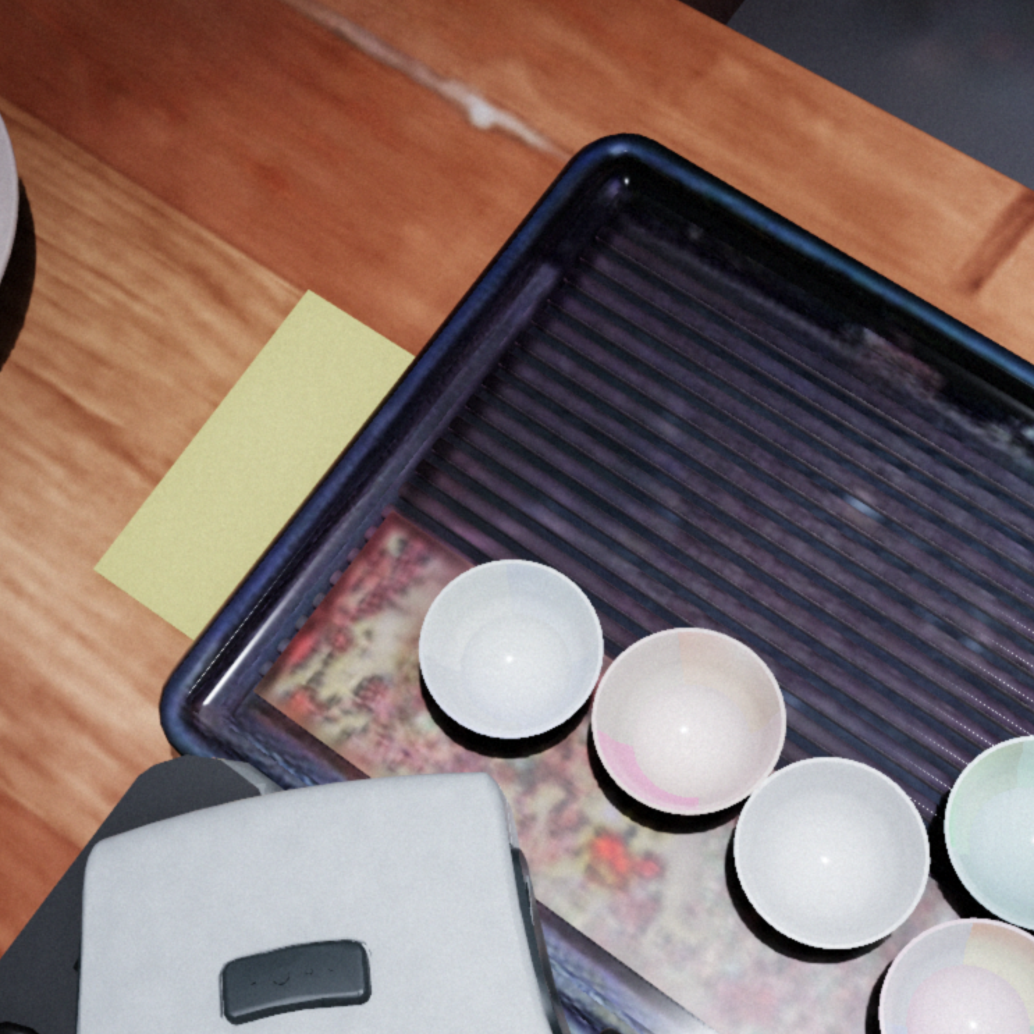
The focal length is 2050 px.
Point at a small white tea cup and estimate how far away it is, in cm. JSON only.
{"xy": [831, 876], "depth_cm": 62.1}
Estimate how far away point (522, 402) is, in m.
0.688
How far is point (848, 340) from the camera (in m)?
0.684
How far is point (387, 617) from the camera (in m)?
0.670
